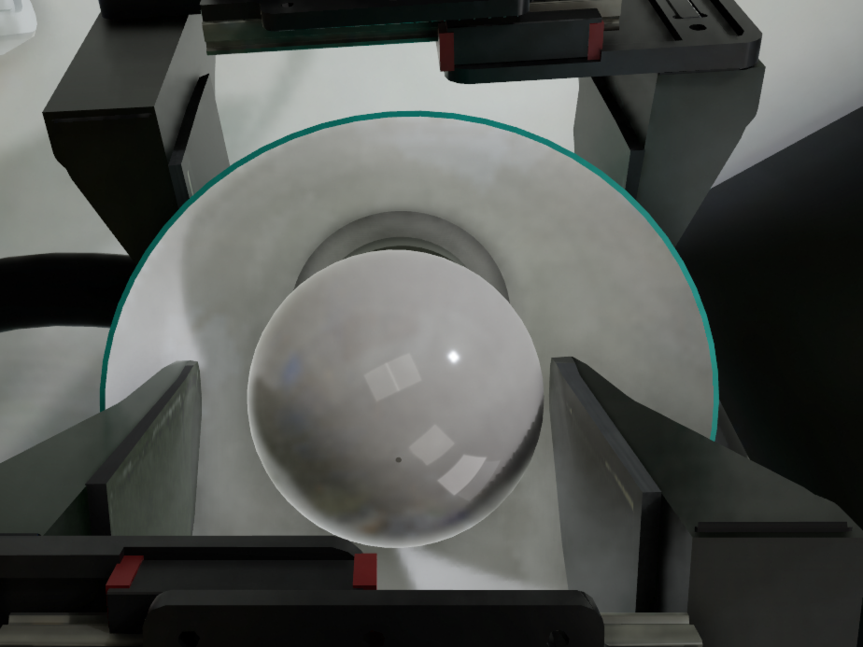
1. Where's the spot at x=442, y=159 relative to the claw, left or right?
Right
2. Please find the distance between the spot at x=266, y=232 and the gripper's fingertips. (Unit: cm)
4.9 centimeters
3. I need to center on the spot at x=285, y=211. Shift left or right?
Left
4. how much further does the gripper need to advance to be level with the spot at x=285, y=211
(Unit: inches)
0.9 inches
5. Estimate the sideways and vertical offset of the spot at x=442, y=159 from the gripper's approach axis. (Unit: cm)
Right by 1.3 centimeters, up by 5.1 centimeters
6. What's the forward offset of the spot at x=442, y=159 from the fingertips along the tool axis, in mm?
16 millimeters
